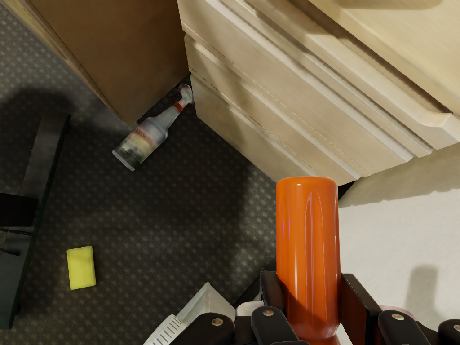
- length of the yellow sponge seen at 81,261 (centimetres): 11
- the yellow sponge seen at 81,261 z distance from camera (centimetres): 93
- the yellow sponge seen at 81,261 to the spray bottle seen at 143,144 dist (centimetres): 39
